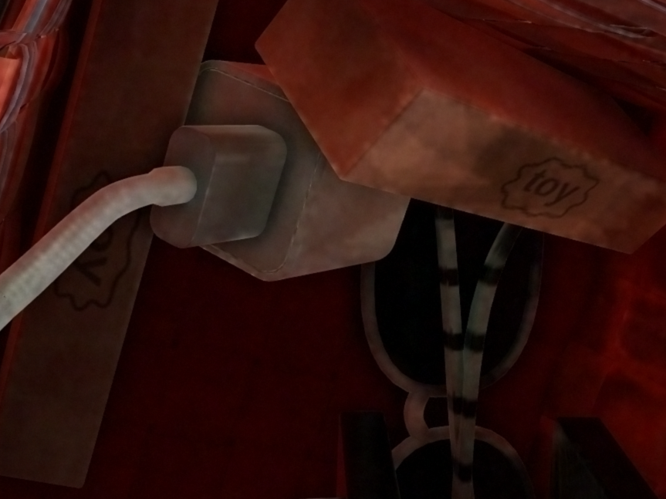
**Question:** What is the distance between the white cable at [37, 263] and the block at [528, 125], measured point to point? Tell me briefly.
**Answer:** Just about 6.6 centimetres.

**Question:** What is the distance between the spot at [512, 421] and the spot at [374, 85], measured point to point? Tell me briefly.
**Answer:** Just about 10.6 centimetres.

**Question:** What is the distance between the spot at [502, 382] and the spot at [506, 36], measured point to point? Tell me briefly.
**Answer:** Just about 6.7 centimetres.

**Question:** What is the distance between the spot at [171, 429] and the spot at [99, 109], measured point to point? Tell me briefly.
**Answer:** Just about 6.8 centimetres.

